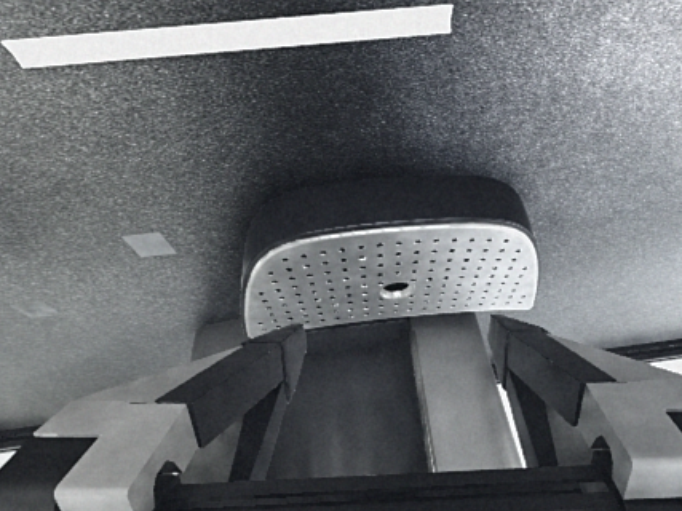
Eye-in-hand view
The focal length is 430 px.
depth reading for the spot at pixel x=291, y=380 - 14.8 centimetres
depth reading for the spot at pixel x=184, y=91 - 17.6 centimetres
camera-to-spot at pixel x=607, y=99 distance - 17.8 centimetres
